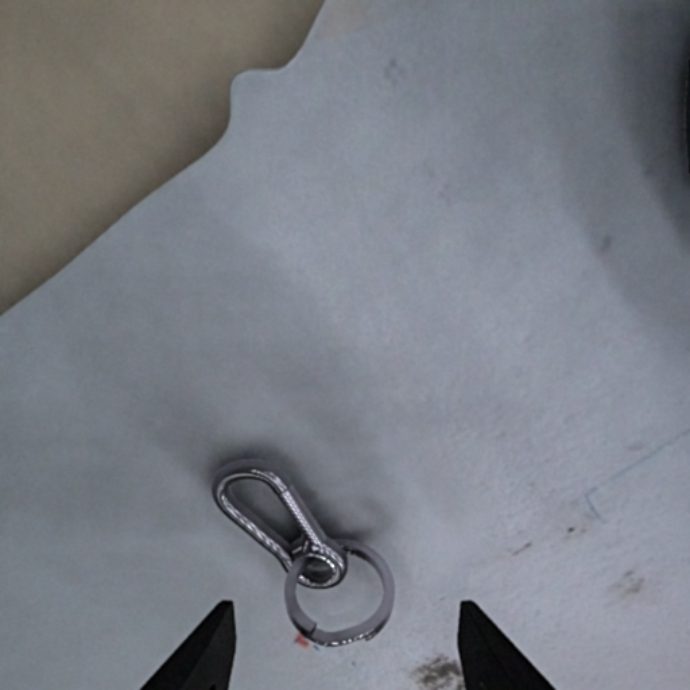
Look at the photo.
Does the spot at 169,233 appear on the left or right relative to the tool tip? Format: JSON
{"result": "left"}
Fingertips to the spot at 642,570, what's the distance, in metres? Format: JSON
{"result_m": 0.099}
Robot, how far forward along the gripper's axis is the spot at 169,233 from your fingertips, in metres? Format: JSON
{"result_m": 0.017}
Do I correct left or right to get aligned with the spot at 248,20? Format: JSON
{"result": "left"}
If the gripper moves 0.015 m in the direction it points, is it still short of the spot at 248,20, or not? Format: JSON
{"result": true}
